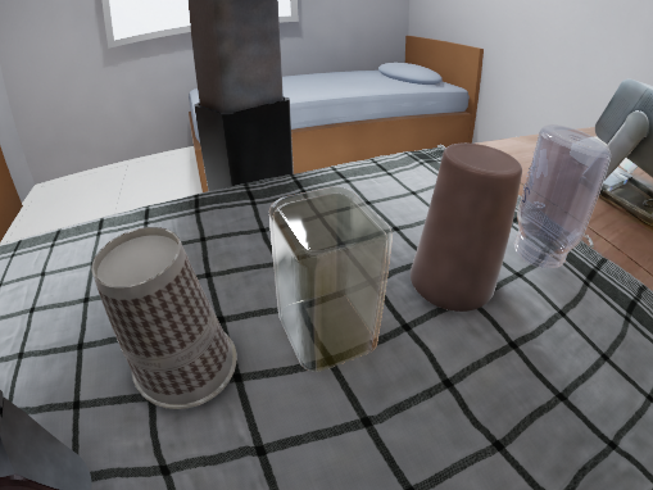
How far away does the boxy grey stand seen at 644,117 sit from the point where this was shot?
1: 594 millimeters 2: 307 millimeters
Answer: 2
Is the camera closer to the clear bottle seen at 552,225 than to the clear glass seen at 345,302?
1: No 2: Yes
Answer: 1
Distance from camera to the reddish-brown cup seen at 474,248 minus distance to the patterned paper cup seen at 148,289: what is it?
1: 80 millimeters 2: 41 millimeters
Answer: 1
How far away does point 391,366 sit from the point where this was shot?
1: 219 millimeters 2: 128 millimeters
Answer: 1
